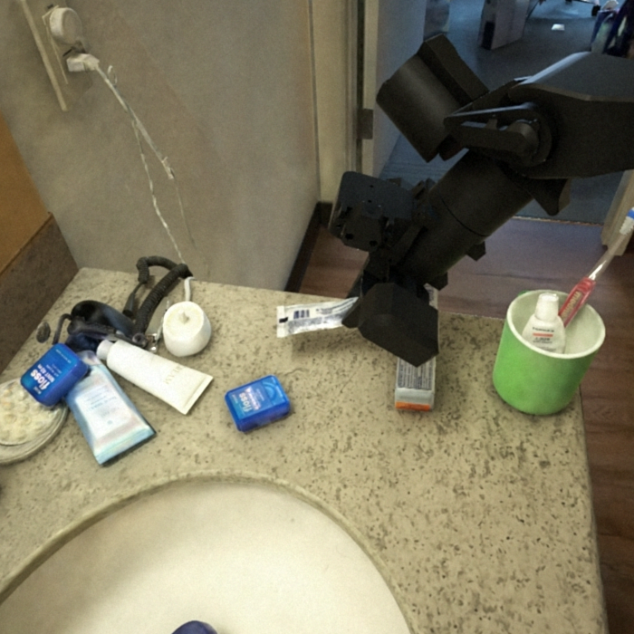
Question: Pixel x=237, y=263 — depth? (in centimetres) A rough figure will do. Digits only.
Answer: 128

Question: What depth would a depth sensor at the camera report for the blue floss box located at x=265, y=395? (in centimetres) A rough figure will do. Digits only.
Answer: 51

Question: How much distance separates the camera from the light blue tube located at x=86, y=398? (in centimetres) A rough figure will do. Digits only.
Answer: 51

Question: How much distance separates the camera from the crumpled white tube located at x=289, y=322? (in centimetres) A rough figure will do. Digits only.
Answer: 53

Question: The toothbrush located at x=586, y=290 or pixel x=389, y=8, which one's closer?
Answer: toothbrush located at x=586, y=290

